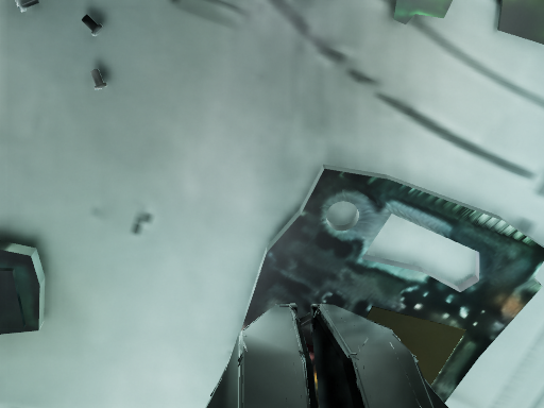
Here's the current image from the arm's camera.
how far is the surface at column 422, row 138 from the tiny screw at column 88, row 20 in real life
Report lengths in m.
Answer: About 0.064m, straight-line.
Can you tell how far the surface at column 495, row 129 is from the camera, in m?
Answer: It's about 0.116m away.
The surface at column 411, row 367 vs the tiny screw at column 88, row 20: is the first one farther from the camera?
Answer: no
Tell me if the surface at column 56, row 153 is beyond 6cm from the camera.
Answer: yes
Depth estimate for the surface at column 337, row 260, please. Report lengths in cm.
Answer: 12.3cm, roughly.
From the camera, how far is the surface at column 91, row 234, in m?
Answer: It's roughly 0.123m from the lens.
